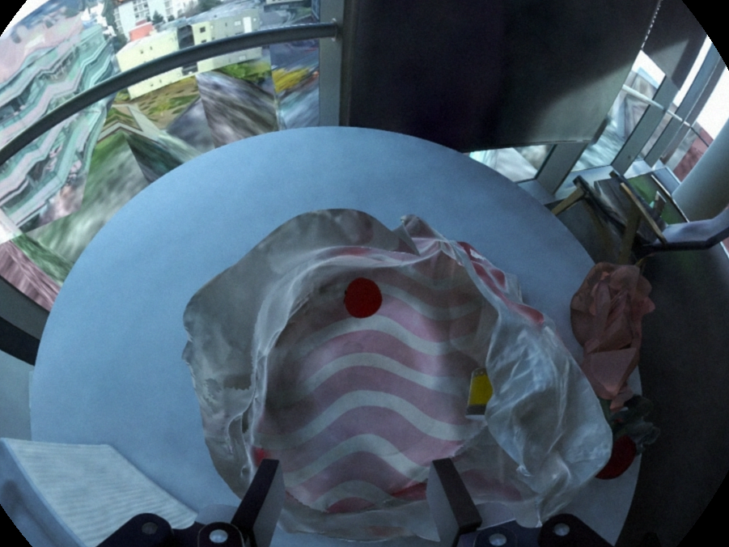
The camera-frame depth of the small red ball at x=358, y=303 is 308 millimeters.
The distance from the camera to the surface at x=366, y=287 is 313 millimeters.
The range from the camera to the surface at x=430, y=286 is 371 millimeters.
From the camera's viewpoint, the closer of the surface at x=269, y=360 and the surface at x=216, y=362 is the surface at x=216, y=362.
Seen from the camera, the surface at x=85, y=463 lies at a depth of 146 millimeters.
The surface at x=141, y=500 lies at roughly 161 millimeters from the camera.
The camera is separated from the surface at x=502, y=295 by 224 millimeters.
